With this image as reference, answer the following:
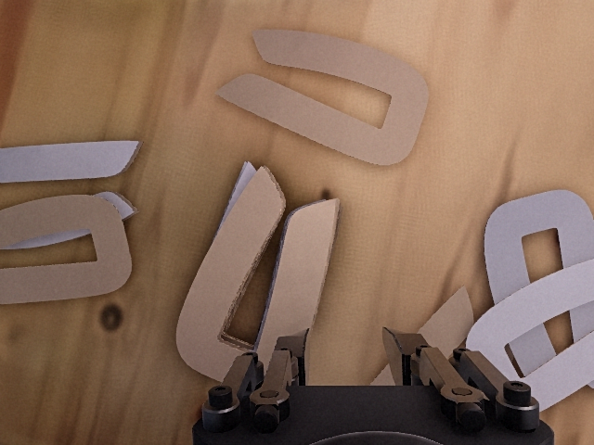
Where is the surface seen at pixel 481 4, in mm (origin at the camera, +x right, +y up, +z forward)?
(110, 131, 261)

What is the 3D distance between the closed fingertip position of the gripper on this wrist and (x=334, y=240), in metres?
0.060

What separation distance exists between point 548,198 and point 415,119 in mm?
90

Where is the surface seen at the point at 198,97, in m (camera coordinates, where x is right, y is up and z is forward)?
(-0.062, 0.079, 0.274)

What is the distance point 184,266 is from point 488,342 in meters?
0.188

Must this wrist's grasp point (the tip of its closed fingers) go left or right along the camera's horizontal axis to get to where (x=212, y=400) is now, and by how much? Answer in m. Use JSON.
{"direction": "left", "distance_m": 0.048}

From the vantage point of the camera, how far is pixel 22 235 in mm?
277

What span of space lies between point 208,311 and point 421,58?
199 mm

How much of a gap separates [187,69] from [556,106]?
0.739 feet

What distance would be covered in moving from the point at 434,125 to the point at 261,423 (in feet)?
0.684

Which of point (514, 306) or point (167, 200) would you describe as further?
point (167, 200)

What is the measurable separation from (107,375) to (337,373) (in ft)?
0.481

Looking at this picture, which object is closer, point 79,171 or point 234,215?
point 234,215

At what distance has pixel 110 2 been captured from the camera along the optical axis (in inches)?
11.02

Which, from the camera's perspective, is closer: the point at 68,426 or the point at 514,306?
the point at 514,306

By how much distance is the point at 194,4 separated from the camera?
275 millimetres

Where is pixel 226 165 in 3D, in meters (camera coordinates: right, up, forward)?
(-0.044, 0.036, 0.272)

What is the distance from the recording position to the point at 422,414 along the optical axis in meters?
0.118

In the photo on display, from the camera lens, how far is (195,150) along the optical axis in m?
0.274

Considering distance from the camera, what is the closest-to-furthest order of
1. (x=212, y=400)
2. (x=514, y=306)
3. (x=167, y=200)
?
1. (x=212, y=400)
2. (x=514, y=306)
3. (x=167, y=200)

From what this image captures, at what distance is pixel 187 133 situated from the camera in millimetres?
275

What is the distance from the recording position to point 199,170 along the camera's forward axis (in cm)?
27.4

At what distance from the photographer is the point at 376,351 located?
264 millimetres

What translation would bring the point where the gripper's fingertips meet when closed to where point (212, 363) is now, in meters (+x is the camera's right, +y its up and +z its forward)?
(-0.076, -0.024, 0.027)

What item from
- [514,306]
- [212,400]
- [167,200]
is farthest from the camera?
[167,200]

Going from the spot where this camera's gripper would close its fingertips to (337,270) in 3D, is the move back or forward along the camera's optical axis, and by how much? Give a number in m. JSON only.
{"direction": "forward", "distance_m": 0.037}

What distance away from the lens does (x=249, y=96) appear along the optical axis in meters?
0.269
